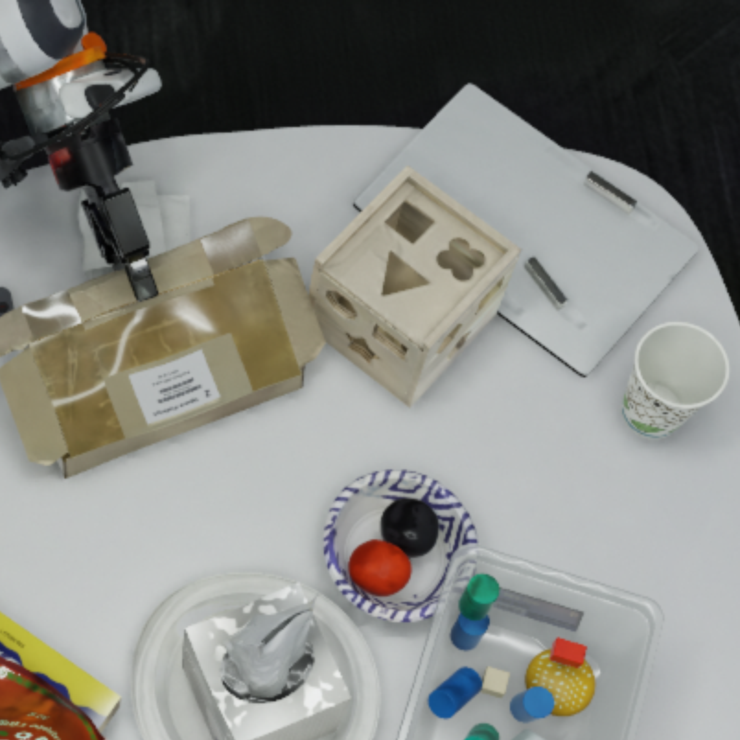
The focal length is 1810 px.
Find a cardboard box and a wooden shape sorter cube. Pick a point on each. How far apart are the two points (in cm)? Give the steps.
Cardboard box: at (76, 385), depth ≈ 173.2 cm
Wooden shape sorter cube: at (400, 321), depth ≈ 170.6 cm
Gap across the image ≈ 31.3 cm
Depth gap = 173.2 - 170.6 = 2.6 cm
Distance = sqrt(gap across the image^2 + depth gap^2) = sqrt(31.3^2 + 2.6^2) = 31.4 cm
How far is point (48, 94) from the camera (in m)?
1.649
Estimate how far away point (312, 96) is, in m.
2.862
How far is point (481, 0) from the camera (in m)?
2.932
